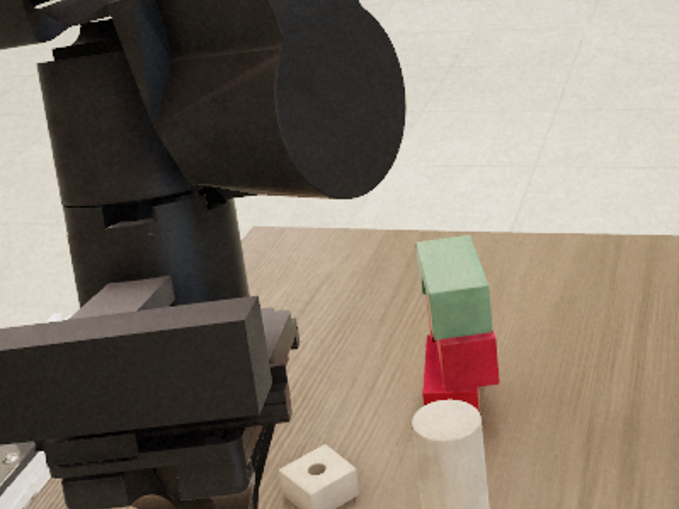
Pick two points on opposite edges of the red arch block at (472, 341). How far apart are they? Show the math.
Real size ≈ 3.1 cm
Opposite edges: (437, 347), (496, 338)
Apparent size = √((496 − 437)² + (347 − 338)²) = 60 px
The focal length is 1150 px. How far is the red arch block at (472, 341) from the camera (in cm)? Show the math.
Distance = focal length × real size ÷ apparent size = 1150 × 3.1 ÷ 60 = 59.4 cm
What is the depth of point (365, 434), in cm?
64.0
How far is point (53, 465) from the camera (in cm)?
35.0
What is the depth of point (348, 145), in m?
0.32
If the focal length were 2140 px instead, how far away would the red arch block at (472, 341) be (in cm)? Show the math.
Distance = focal length × real size ÷ apparent size = 2140 × 3.1 ÷ 60 = 110.6 cm
